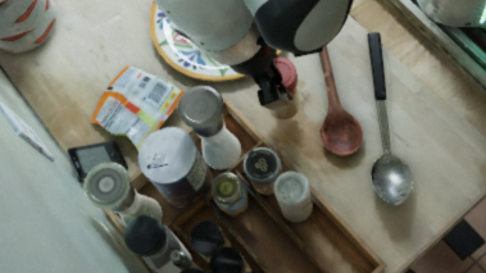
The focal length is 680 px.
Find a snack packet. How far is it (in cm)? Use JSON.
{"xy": [144, 108], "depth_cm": 113.8}
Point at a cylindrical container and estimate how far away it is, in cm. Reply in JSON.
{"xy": [186, 178], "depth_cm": 96.5}
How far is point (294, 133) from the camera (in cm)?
111.0
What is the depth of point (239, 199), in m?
1.006
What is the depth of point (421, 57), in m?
1.202
